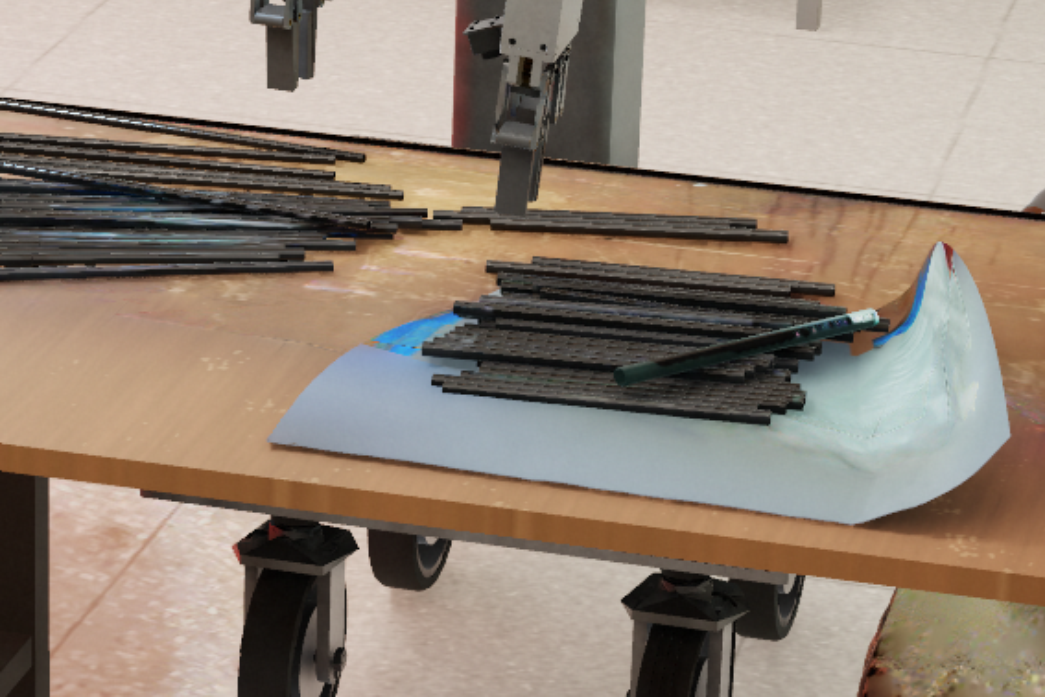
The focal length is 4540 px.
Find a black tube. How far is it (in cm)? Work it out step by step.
Location: (760, 235)
Endpoints: (490, 223), (788, 237)
Span in the image = sqrt((788 - 490)**2 + (237 - 223)**2) = 298 px
Physical span ~ 22.8 cm
Depth = focal length * physical span / span in the image = 4540 * 22.8 / 298 = 347.4 cm
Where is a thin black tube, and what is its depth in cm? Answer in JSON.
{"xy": [277, 144], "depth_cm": 362.5}
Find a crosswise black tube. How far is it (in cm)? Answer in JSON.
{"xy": [780, 340], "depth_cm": 318.5}
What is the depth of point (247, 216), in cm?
344.2
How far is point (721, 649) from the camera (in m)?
3.883
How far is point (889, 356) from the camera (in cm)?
321.3
